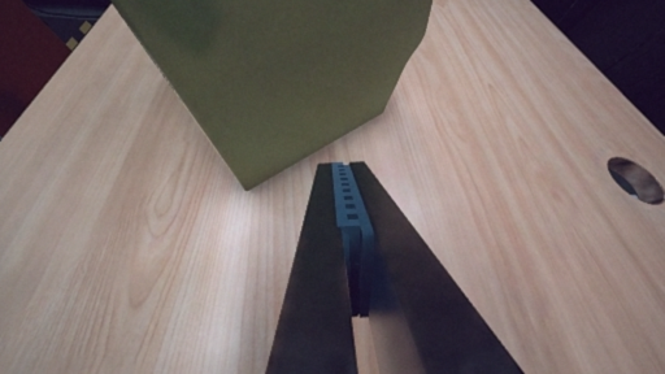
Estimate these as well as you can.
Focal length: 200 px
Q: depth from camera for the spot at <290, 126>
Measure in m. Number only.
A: 0.117
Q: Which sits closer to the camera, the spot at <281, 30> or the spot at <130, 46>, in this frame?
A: spot at <281, 30>
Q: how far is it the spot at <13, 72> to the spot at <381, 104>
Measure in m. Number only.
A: 0.518
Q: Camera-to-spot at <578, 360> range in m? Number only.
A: 0.116
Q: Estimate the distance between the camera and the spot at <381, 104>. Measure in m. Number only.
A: 0.170
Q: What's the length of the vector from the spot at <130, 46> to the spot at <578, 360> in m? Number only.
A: 0.421
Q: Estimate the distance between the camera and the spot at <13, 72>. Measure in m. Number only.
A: 0.283
